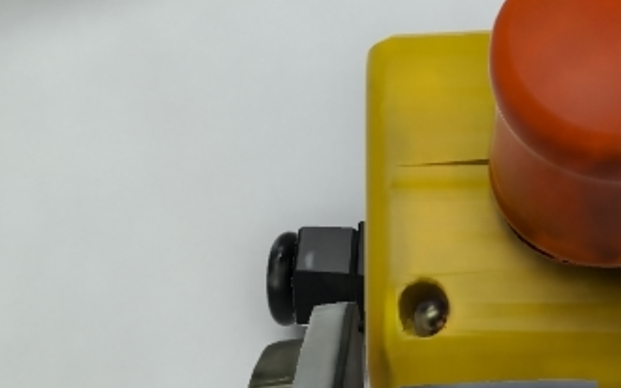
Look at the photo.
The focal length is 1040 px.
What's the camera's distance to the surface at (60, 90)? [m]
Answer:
0.269
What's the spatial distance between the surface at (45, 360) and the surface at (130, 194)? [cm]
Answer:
4.3
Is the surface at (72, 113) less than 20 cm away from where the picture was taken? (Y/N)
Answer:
N.
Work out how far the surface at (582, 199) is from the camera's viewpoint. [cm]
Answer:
14.4
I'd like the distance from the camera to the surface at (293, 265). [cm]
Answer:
20.9
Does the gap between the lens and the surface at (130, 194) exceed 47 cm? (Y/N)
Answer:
N.
